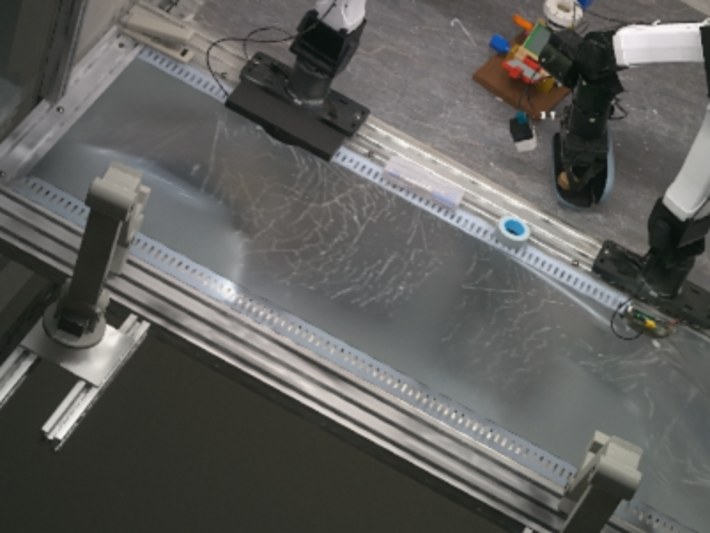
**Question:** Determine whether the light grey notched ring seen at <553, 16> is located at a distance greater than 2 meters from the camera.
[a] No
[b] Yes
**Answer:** b

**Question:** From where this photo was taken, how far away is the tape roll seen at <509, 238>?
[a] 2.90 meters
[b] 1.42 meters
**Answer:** a

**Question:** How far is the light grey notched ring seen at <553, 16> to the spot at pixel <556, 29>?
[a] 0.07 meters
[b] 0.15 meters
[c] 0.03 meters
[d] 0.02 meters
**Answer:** c

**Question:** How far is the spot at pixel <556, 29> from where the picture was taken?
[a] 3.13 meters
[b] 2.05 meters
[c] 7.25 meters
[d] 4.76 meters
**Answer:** a

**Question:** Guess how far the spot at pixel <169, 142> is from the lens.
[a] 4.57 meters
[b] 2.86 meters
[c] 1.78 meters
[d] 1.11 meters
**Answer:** b

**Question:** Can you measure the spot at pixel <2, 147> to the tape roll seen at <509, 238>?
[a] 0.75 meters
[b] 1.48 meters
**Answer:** a

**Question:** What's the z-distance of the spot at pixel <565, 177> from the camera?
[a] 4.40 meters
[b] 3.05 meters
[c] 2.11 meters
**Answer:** b

